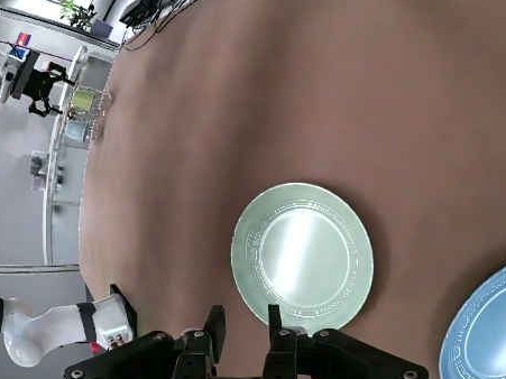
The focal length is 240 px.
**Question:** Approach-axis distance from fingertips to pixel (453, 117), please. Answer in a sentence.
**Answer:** Along the gripper's pointing direction, pixel (453, 117) lies ahead of the fingertips by 4.7 centimetres.

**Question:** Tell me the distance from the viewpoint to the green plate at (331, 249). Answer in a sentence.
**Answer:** The picture puts the green plate at (331, 249) at a depth of 28.6 centimetres.

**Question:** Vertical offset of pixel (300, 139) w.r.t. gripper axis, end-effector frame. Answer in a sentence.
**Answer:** Measured in the wrist cam image, pixel (300, 139)'s vertical distance from the end effector's aim line is 16.7 centimetres up.

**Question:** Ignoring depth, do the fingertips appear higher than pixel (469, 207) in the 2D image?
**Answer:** No.

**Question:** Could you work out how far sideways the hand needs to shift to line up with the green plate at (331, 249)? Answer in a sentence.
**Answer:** The left-right offset of the green plate at (331, 249) with respect to the end effector is 9.7 centimetres to the right.

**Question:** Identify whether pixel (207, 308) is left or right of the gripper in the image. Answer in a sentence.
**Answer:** Measured against the claw, pixel (207, 308) lies left.

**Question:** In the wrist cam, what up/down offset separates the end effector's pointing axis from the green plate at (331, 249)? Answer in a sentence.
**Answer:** On the wrist cam picture, the green plate at (331, 249) is away from where the fingers aim, vertically, by 2.2 centimetres up.

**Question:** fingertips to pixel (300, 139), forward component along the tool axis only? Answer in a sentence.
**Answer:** In the gripper's forward direction, the gap from the tips to pixel (300, 139) measures 16.7 centimetres.

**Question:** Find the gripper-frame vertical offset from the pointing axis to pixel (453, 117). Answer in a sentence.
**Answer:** To bring the jaws onto pixel (453, 117) vertically in the wrist view, the gripper should travel 17.3 centimetres up.

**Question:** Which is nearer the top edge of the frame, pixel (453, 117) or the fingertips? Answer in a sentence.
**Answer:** Pixel (453, 117) is closer to the top edge than the fingertips.

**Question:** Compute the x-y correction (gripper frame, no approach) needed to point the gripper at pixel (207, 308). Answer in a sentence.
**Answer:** To line the gripper up with pixel (207, 308) in its own frame, it should move 8.8 centimetres to the left and 11.7 centimetres down.

